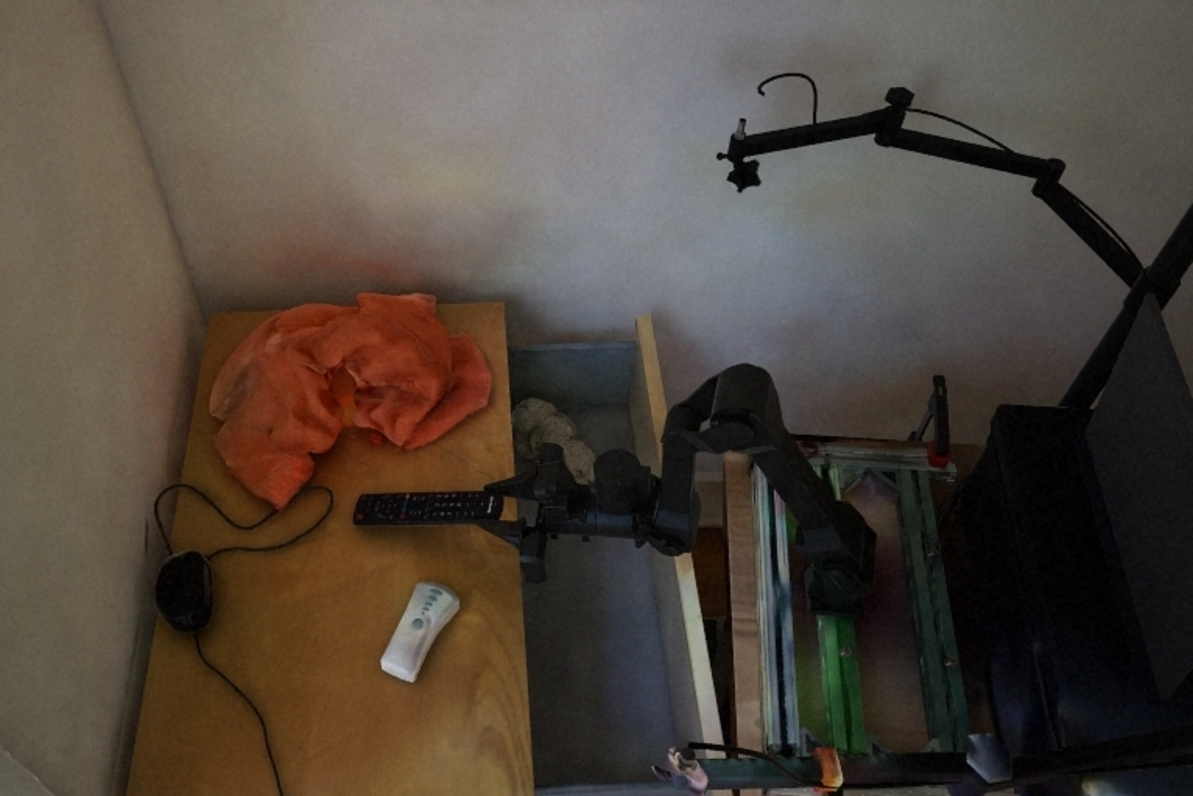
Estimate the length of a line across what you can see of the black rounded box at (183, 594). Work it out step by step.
Physical span ≈ 10.7 cm
Opposite edges: (183, 551), (183, 632)
Span in the image = 632 − 551 = 81 px
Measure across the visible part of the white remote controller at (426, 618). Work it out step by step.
Physical span ≈ 12.9 cm
Opposite edges: (399, 677), (442, 585)
Span in the image = √((442 − 399)² + (677 − 585)²) = 102 px
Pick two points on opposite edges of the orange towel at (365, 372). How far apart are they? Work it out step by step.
Physical span ≈ 37.8 cm
Opposite edges: (215, 441), (448, 335)
Span in the image = √((448 − 215)² + (441 − 335)²) = 256 px
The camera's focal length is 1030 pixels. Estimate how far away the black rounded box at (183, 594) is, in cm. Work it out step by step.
Distance from the camera = focal length × physical span ÷ span in the image = 1030 × 10.7 ÷ 81 = 136.1 cm
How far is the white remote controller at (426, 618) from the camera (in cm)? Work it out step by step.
Distance from the camera = focal length × physical span ÷ span in the image = 1030 × 12.9 ÷ 102 = 130.3 cm
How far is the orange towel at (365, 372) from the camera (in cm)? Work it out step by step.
Distance from the camera = focal length × physical span ÷ span in the image = 1030 × 37.8 ÷ 256 = 152.1 cm
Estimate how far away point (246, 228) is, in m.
1.61
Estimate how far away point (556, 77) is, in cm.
141.1
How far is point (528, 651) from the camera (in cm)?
154.5
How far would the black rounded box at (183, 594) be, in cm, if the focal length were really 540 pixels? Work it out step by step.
Distance from the camera = focal length × physical span ÷ span in the image = 540 × 10.7 ÷ 81 = 71.3 cm
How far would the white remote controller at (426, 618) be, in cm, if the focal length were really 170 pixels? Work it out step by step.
Distance from the camera = focal length × physical span ÷ span in the image = 170 × 12.9 ÷ 102 = 21.5 cm
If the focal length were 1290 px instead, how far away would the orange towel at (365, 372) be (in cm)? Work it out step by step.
Distance from the camera = focal length × physical span ÷ span in the image = 1290 × 37.8 ÷ 256 = 190.5 cm
